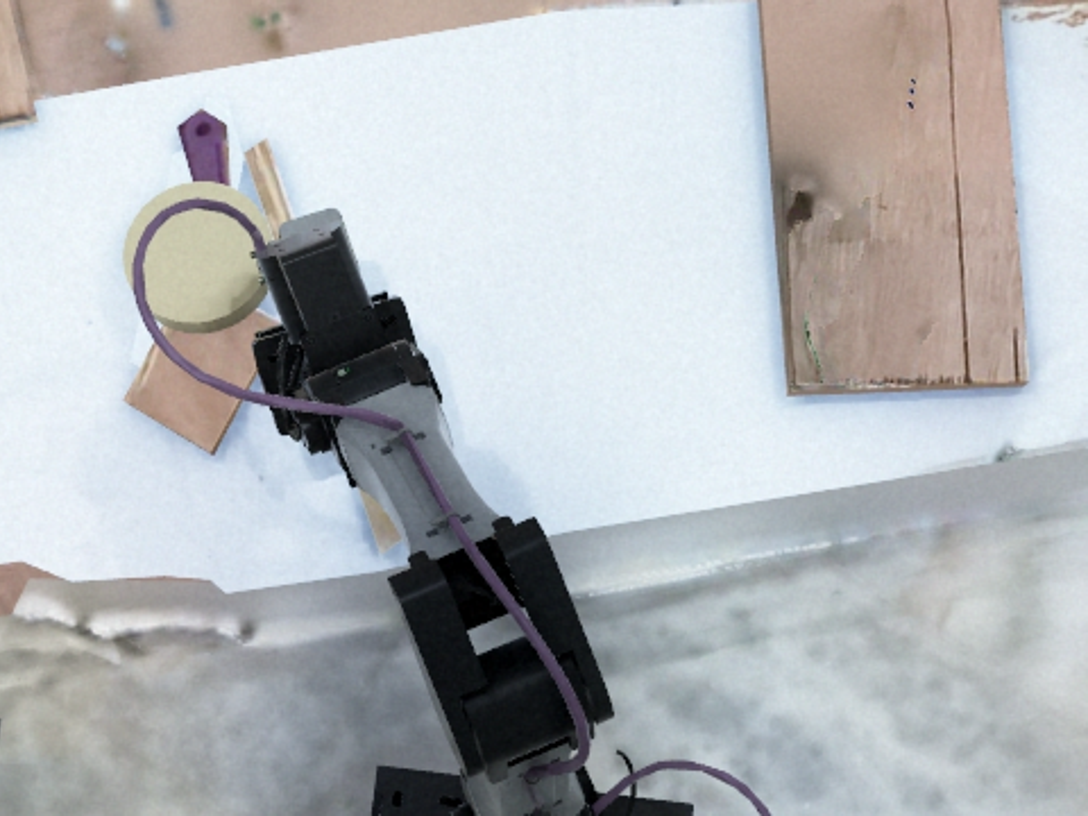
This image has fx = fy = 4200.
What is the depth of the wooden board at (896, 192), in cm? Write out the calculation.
Actual size ≈ 16.3 cm
Endpoints: (773, 202), (1015, 184)
Size in the image = sqrt((1015 - 773)^2 + (202 - 184)^2) = 243 px
Depth = focal length * actual size / size in the image = 4200 * 16.3 / 243 = 281.7 cm
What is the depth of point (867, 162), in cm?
281.8
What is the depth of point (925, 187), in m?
2.82
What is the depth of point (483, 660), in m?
2.36
